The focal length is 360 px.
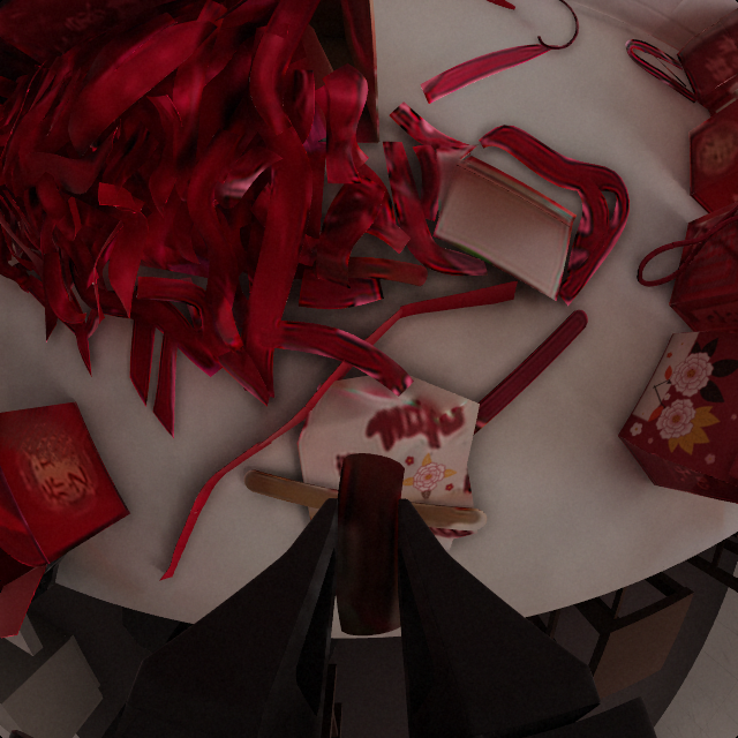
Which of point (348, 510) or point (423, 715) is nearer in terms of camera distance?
point (423, 715)

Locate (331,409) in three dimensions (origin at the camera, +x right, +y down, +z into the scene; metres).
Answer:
(-0.021, 0.023, 0.204)

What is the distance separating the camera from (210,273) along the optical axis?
0.605 feet

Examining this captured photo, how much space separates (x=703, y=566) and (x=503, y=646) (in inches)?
70.15

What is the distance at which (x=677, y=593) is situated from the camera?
0.543m

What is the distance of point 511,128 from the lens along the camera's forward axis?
200 millimetres

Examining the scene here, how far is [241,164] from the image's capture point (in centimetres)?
14.4

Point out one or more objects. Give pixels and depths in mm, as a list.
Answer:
- red ribbon (281, 232): 169 mm
- dark red strap (579, 318): 209 mm

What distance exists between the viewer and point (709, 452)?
0.139 meters

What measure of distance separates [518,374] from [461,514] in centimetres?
9.2

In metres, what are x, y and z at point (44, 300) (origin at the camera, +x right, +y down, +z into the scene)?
(-0.264, -0.056, 0.203)

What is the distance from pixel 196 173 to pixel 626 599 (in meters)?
1.732

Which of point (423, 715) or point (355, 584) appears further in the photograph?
point (355, 584)

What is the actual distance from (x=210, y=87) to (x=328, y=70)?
0.375 feet

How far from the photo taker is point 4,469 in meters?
0.120

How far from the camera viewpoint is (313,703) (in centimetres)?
6.0

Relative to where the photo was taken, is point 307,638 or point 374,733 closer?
point 307,638

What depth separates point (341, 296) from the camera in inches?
7.96
